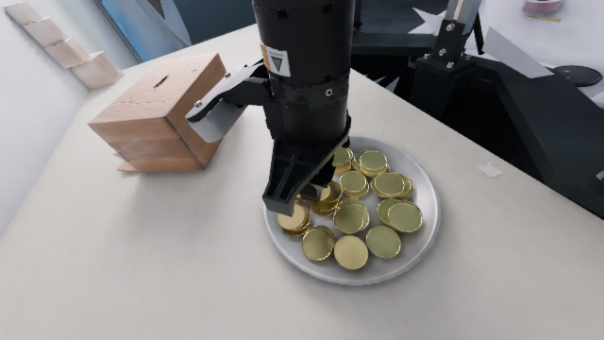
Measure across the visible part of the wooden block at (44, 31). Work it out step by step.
Physical size ~ 7.1 cm
Opposite edges: (36, 40), (55, 21)
Apparent size = sqrt((55 - 36)**2 + (40 - 21)**2) = 27 px
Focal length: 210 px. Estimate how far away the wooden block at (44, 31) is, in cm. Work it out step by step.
Distance = focal length * physical size / apparent size = 210 * 7.1 / 27 = 55.2 cm
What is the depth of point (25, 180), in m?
0.383
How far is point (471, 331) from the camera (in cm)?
16.6
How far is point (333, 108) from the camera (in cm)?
14.4
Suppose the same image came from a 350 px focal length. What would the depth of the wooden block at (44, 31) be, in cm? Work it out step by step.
Distance = focal length * physical size / apparent size = 350 * 7.1 / 27 = 92.0 cm
